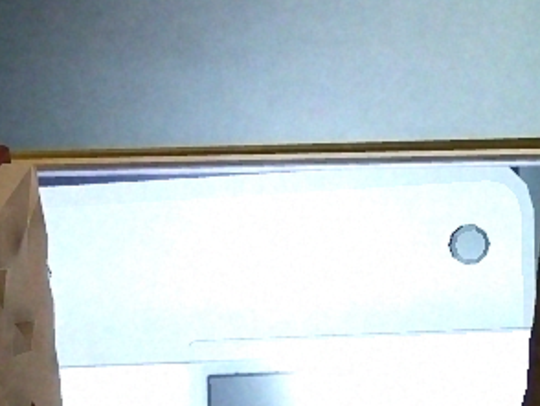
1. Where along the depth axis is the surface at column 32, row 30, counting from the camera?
approx. 12.7 cm
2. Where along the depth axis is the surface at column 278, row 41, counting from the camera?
approx. 13.1 cm
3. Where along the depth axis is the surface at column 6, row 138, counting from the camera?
approx. 13.1 cm
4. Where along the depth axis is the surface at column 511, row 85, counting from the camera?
approx. 13.6 cm
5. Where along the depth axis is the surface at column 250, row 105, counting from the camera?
approx. 13.3 cm
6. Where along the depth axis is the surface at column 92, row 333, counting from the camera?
approx. 17.0 cm
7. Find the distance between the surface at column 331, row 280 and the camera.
approx. 17.4 cm
